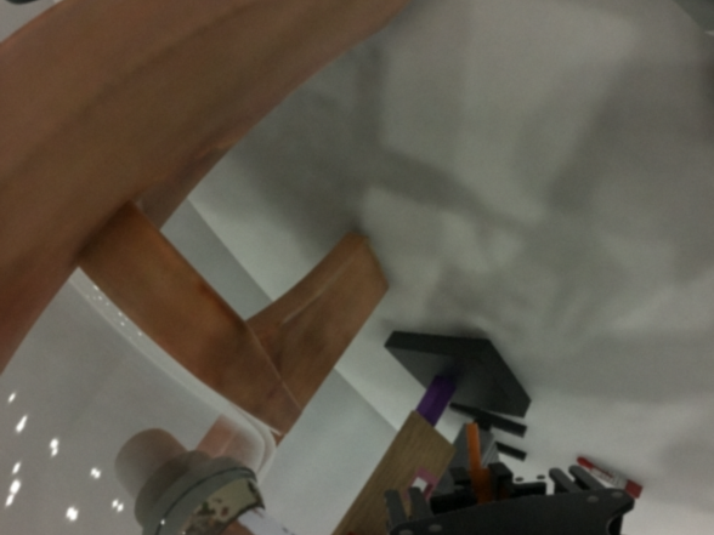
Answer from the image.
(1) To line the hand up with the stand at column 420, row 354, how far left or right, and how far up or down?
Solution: Just 23 millimetres left and 62 millimetres up.
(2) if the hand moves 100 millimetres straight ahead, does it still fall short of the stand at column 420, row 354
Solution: No.
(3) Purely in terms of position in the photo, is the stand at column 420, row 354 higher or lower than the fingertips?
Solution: The stand at column 420, row 354 is higher in the photo.
